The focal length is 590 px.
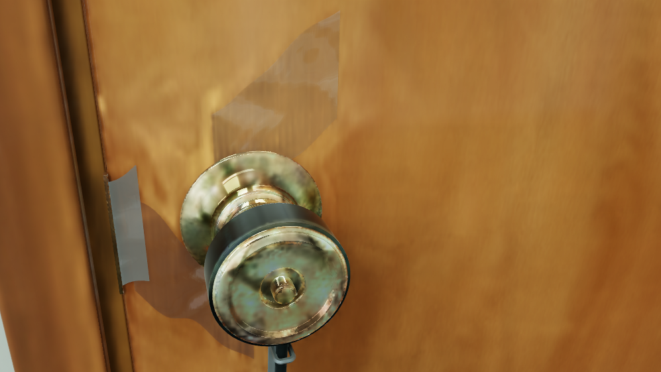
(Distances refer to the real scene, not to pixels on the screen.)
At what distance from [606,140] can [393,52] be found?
143 millimetres

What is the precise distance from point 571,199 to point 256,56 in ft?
0.66

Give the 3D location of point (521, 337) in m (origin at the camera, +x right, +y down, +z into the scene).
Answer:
(0.120, 0.095, 0.373)

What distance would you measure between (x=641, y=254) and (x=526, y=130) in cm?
13.7

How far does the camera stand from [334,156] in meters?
0.28

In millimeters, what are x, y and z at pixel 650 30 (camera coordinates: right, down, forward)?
(167, -81, 308)

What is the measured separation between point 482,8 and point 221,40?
121mm

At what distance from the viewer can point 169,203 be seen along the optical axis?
266 millimetres

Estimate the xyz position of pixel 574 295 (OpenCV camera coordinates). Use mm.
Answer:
(154, 69, 372)

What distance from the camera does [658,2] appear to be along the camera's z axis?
0.30 m

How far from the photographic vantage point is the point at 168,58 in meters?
0.24

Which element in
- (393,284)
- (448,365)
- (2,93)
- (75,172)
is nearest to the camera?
(2,93)

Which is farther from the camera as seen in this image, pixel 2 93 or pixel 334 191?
pixel 334 191

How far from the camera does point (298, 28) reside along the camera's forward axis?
252 millimetres

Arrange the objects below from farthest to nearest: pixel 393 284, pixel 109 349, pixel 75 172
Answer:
pixel 393 284, pixel 109 349, pixel 75 172

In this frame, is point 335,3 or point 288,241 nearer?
point 288,241

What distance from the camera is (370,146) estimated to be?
28.6 cm

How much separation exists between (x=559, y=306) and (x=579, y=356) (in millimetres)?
53

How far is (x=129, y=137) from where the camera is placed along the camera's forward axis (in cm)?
24.9

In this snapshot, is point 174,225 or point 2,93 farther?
point 174,225

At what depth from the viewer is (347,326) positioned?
326 mm

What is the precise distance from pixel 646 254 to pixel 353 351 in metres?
0.20

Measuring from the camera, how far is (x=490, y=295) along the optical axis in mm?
350
